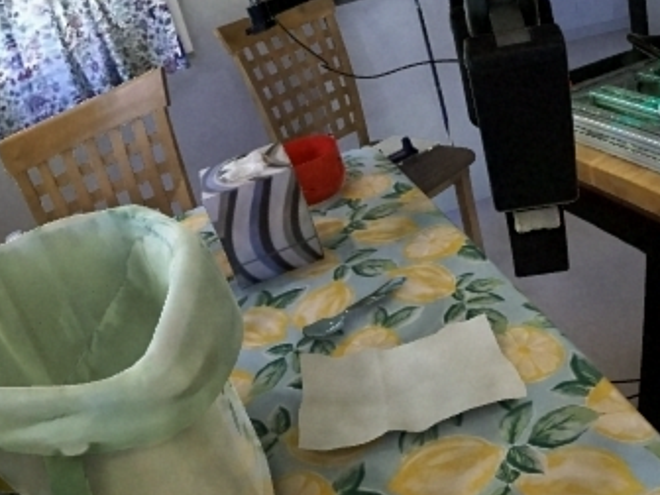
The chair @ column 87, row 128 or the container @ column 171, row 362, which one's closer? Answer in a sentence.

Looking at the container @ column 171, row 362 and the chair @ column 87, row 128, the camera sits closer to the container.

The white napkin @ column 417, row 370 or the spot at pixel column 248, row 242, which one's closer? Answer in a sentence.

Looking at the spot at pixel column 248, row 242 and the white napkin @ column 417, row 370, the camera sits closer to the white napkin @ column 417, row 370.

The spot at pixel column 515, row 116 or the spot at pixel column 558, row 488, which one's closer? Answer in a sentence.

Looking at the spot at pixel column 558, row 488 and the spot at pixel column 515, row 116, the camera sits closer to the spot at pixel column 515, row 116.

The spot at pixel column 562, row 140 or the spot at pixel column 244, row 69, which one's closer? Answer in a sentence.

Looking at the spot at pixel column 244, row 69 and the spot at pixel column 562, row 140, the camera sits closer to the spot at pixel column 562, row 140.

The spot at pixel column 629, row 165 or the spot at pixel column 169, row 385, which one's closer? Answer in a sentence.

Looking at the spot at pixel column 169, row 385 and the spot at pixel column 629, row 165, the camera sits closer to the spot at pixel column 169, row 385.

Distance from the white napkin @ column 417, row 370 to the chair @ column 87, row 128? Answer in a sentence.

The 3D distance between the chair @ column 87, row 128 and the white napkin @ column 417, row 370 comes to 1.064 m.

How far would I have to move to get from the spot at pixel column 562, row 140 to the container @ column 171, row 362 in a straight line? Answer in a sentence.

The estimated distance from the container @ column 171, row 362 to the spot at pixel column 562, row 140 is 0.223 m.

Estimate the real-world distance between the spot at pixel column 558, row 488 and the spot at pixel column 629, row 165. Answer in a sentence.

The spot at pixel column 558, row 488 and the spot at pixel column 629, row 165 sit about 0.405 m from each other.

